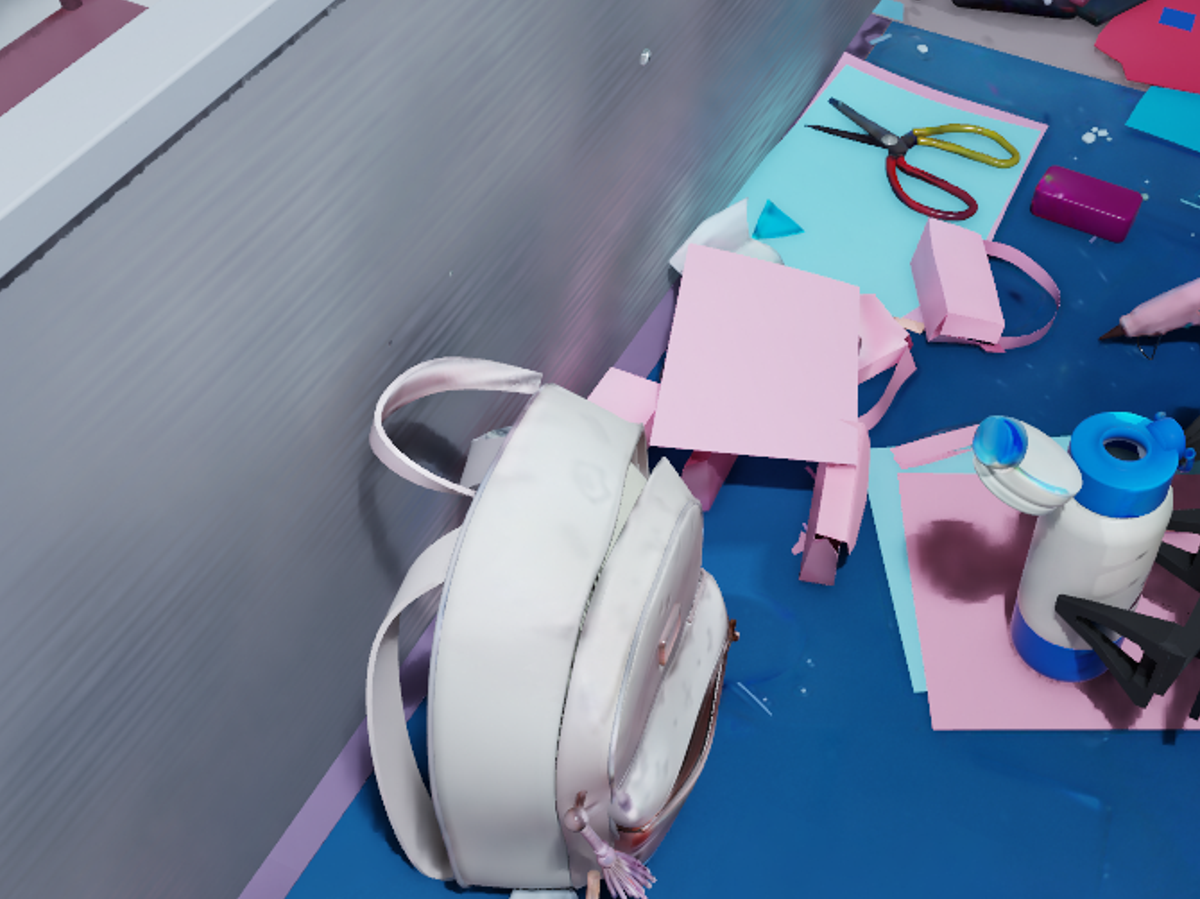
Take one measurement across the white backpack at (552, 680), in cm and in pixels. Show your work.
True size ≈ 28.4 cm
Opposite edges: (551, 888), (555, 385)
Size in the image = √((555 - 551)² + (888 - 385)²) = 503 px
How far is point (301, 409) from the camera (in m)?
0.69
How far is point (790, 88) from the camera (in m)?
1.28
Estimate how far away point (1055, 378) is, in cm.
111.7
